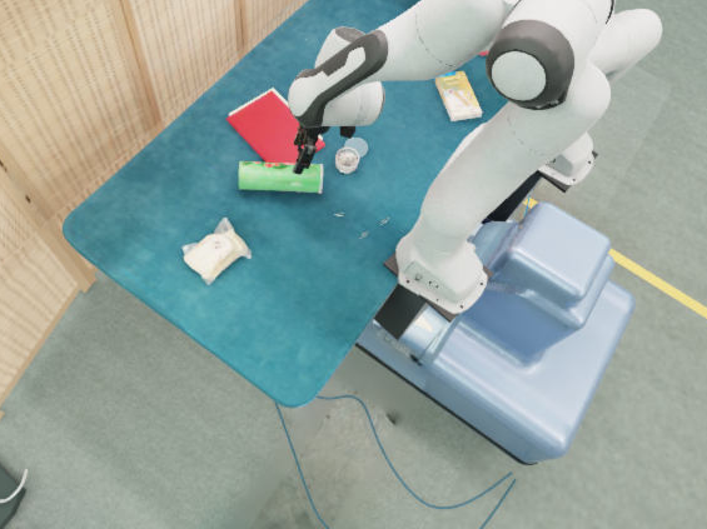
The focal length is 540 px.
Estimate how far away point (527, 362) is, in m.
1.546
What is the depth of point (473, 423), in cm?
164.7
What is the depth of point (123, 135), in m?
1.595
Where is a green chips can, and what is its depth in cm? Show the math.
Pixel: (275, 176)
Edge pixels: (239, 175), (320, 178)
Span in the image = sqrt((320 - 239)^2 + (178 - 175)^2) = 81 px
Physical span: about 19.1 cm
Distance = focal length * physical span / span in the image = 540 * 19.1 / 81 = 127.3 cm
